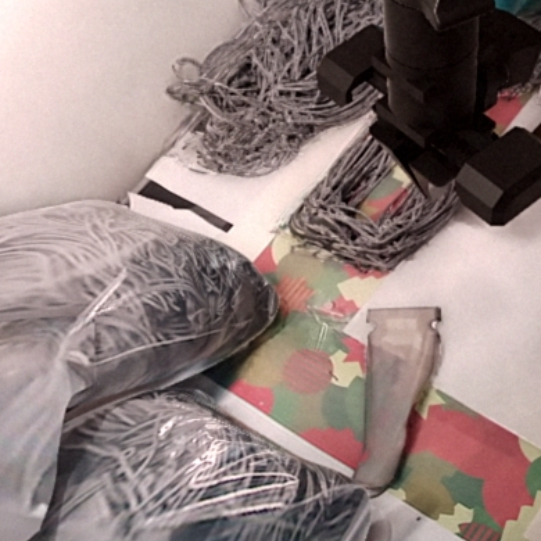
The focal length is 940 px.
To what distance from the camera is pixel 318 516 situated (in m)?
0.578

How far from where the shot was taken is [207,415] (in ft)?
2.033

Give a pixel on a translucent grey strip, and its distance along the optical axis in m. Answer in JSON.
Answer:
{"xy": [396, 362], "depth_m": 0.688}

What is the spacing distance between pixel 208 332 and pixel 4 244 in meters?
0.151

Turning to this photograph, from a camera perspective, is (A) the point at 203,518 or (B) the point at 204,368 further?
(B) the point at 204,368

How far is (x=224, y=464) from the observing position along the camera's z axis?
22.94 inches

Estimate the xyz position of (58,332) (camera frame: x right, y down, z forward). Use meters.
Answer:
(-0.133, 0.039, 0.589)

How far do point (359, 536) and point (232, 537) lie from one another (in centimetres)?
8.7

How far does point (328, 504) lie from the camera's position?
22.94 inches

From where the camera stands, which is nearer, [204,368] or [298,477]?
[298,477]

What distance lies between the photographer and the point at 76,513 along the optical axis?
57.9 centimetres

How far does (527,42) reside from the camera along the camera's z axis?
0.636 meters

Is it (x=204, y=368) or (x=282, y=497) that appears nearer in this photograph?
(x=282, y=497)

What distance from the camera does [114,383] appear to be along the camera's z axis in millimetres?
611

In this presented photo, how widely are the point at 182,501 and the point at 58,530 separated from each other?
8.0cm

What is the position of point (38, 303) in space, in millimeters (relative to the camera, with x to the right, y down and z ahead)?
(-153, 22, 618)

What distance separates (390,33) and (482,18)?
0.105 metres

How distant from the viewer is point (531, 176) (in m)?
0.599
